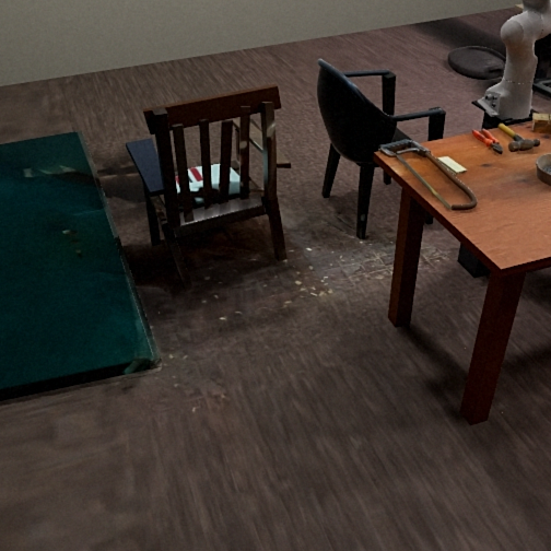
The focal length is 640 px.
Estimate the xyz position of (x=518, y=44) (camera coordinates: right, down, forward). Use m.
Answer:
(0.874, -0.832, 2.335)

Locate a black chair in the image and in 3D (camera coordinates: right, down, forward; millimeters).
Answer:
(364,118), at (391, -691, 2833)

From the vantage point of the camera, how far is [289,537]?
6.550 ft

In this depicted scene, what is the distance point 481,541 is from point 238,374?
1032 millimetres

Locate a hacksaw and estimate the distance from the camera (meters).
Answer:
[414, 147], 2.324 meters

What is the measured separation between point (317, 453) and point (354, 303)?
0.82m

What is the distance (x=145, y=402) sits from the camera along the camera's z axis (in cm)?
243.1

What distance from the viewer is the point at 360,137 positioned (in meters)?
2.92

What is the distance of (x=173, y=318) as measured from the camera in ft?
9.24

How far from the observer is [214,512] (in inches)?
81.34

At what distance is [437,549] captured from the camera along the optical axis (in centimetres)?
196.3

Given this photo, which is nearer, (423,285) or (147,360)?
(147,360)

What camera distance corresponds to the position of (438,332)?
270.9 cm

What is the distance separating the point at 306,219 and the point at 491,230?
1602 mm

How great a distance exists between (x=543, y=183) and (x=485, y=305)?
0.46m

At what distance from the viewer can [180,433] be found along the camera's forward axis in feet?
7.59

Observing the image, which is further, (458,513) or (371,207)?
(371,207)

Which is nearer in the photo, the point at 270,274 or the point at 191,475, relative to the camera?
the point at 191,475

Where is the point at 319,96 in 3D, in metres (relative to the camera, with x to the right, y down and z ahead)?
(0.214, -0.866, 3.106)
